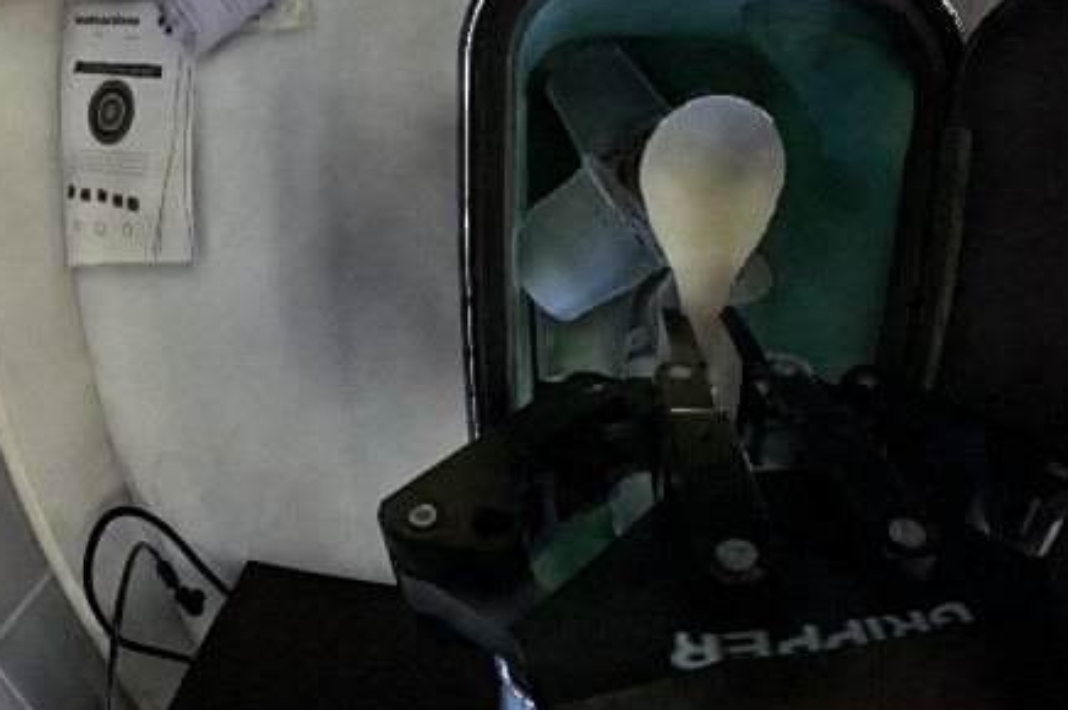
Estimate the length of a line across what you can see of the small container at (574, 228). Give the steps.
Real size ≈ 4.3 cm
Opposite edges: (542, 201), (621, 292)
Size in pixels = √((621 − 542)² + (292 − 201)²) = 121 px
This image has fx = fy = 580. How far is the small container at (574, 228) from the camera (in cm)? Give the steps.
Depth = focal length × real size ÷ size in pixels = 580 × 4.3 ÷ 121 = 20.6 cm
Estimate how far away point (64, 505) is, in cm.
28.6
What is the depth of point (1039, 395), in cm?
10.4
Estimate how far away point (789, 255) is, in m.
0.204
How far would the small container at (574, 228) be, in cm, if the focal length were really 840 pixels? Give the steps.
Depth = focal length × real size ÷ size in pixels = 840 × 4.3 ÷ 121 = 29.9 cm
